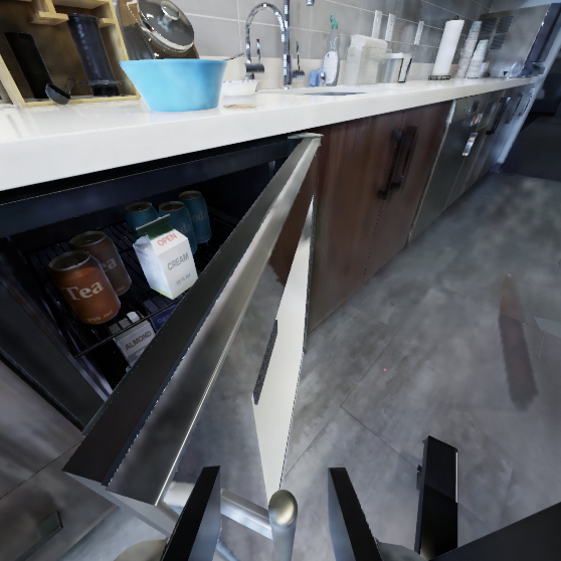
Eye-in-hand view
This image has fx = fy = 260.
Taking the mini fridge door near column 194, row 366 as the reference, the black coffee scoop near column 60, row 96 is farther away by 42.5 centimeters.
Weighing the dishwasher near column 473, row 109 against the surface at column 539, row 407 for camera distance, the nearer is the surface at column 539, row 407.
In this image, the depth of the surface at column 440, row 326 is roughly 119.3 centimeters.
